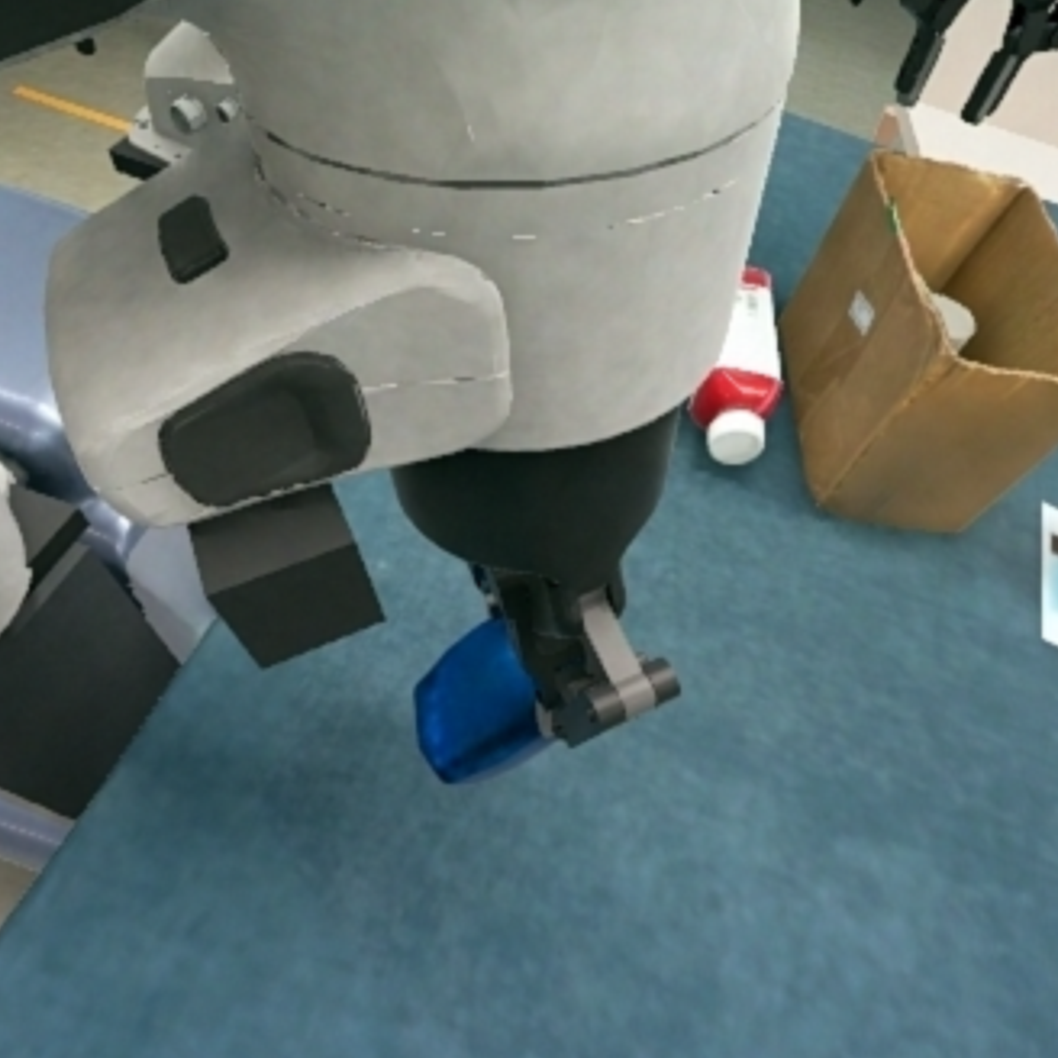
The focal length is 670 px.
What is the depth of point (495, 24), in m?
0.074
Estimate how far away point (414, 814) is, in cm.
37.3
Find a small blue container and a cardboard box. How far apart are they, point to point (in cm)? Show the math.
Small blue container: pixel (504, 733), depth ≈ 26.8 cm
Cardboard box: pixel (856, 414), depth ≈ 48.1 cm
Gap in the image plane ≈ 30.4 cm
Depth gap = 48.1 − 26.8 = 21.3 cm
Straight-line distance = √(gap in the image plane² + depth gap²) = √(30.4² + 21.3²) = 37.1 cm
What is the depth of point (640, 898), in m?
0.371
